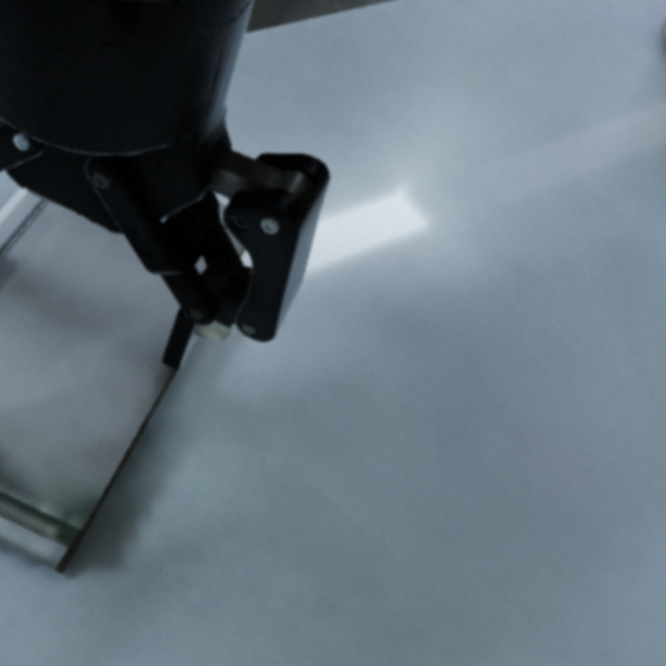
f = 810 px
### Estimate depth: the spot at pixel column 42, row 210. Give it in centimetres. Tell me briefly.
The camera sees the spot at pixel column 42, row 210 at a depth of 33.4 cm.

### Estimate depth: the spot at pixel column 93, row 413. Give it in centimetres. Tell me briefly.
The camera sees the spot at pixel column 93, row 413 at a depth of 28.6 cm.

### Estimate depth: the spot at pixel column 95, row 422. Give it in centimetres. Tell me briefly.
The camera sees the spot at pixel column 95, row 422 at a depth of 28.4 cm.

